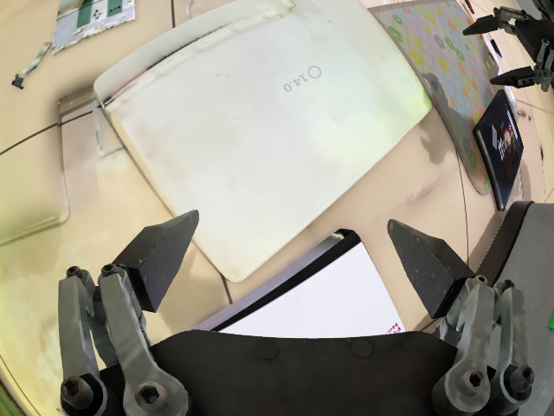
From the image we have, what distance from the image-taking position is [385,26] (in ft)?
0.927

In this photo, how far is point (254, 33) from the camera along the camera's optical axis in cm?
20.8

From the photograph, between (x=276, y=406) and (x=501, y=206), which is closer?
(x=276, y=406)

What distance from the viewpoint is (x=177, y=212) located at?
0.648 ft

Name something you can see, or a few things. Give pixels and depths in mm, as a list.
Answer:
- black flat rectangular box [508,150]: 370 mm
- large whitish flat box [283,77]: 219 mm

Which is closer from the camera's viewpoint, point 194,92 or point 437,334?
point 194,92

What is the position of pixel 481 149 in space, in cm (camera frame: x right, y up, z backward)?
(39.8, 11.4, -33.8)

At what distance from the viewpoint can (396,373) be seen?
35 mm

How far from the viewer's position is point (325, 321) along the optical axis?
0.232 m

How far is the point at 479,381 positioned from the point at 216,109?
0.234 metres

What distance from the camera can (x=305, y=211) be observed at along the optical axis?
0.754 ft

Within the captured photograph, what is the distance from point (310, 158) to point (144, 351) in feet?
0.713

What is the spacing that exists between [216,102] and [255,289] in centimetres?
18.5

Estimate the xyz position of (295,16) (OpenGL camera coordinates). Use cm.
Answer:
(2.2, 22.5, -21.9)

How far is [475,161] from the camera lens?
340mm

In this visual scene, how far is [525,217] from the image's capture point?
27.6 cm

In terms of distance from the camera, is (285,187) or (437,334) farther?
(437,334)

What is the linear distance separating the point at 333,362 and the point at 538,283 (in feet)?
1.261
